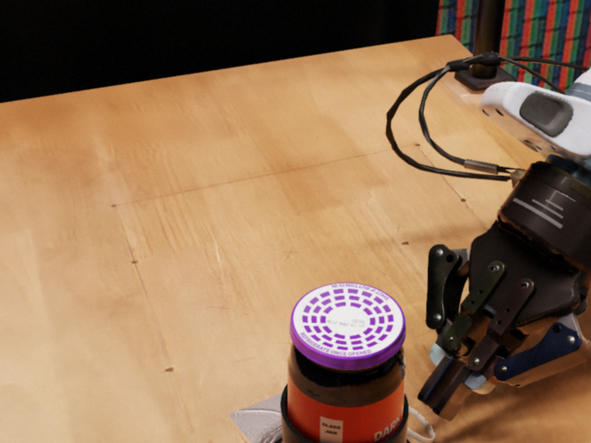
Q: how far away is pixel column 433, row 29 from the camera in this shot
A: About 140.0 cm
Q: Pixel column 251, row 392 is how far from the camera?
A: About 70.5 cm
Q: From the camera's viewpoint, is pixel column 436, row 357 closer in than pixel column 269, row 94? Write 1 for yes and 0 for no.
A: 1
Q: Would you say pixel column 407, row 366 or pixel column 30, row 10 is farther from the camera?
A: Pixel column 30, row 10
